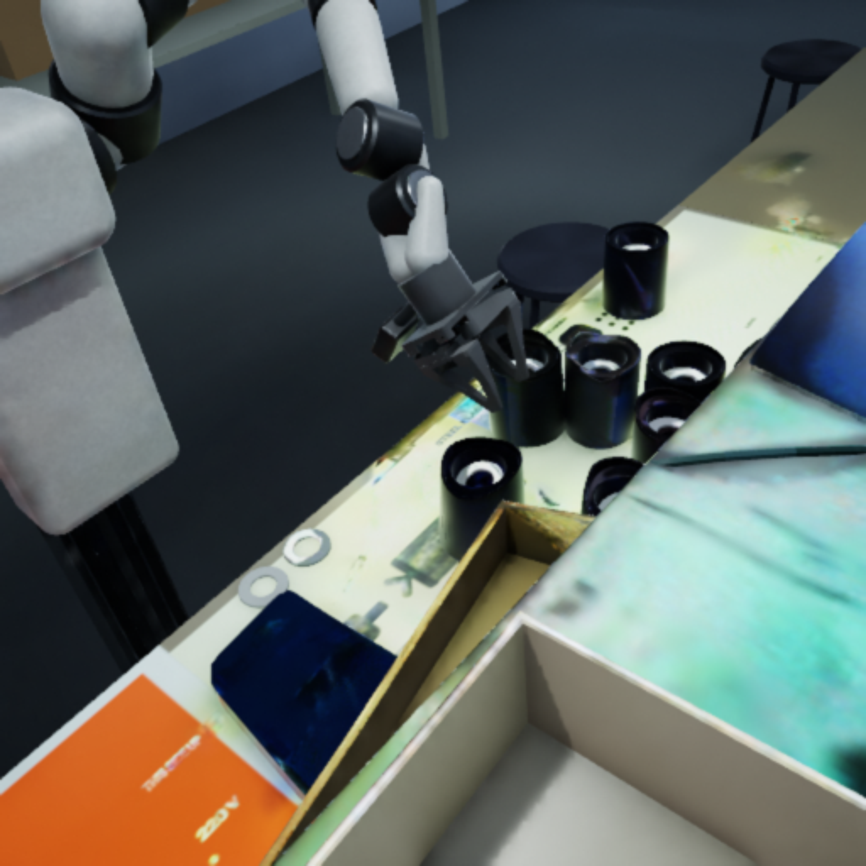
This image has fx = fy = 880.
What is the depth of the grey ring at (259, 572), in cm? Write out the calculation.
True size ≈ 5.8 cm
Edges: (242, 600), (283, 570)
Apparent size = √((283 − 242)² + (600 − 570)²) = 51 px
Distance = focal length × true size ÷ apparent size = 880 × 5.8 ÷ 51 = 100.1 cm
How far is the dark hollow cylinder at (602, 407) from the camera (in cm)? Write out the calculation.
True size ≈ 14.5 cm
Edges: (602, 334), (602, 449)
Apparent size = 449 − 334 = 115 px
Distance = focal length × true size ÷ apparent size = 880 × 14.5 ÷ 115 = 111.0 cm
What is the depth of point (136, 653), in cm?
121.6
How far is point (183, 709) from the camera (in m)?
0.891
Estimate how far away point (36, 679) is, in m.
1.862
